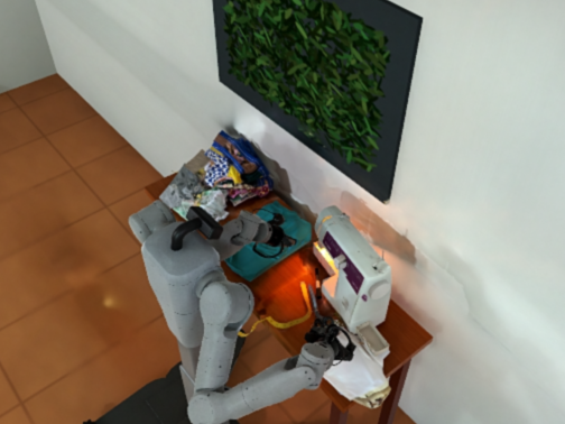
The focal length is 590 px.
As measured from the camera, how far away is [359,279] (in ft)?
6.254

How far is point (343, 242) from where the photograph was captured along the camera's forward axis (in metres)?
1.975

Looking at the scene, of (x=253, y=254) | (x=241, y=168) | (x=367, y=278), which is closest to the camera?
(x=367, y=278)

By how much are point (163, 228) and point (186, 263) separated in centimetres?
16.4

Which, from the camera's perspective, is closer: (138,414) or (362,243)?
(362,243)

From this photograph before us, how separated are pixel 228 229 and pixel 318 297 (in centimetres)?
46.2

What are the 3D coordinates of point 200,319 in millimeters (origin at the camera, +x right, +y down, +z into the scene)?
(-251, 326, 1805)

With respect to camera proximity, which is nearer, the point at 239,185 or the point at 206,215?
the point at 206,215

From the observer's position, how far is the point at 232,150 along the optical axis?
8.421 ft

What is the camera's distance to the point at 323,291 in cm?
213.3

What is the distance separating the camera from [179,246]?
166.4 cm

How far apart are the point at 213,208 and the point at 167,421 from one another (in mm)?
973

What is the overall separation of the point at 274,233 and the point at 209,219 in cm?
40.8

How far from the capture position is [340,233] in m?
2.003

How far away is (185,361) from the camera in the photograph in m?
2.088

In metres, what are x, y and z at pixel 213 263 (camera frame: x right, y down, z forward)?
(-0.195, 0.144, 1.672)

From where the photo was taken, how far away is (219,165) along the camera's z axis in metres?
2.515
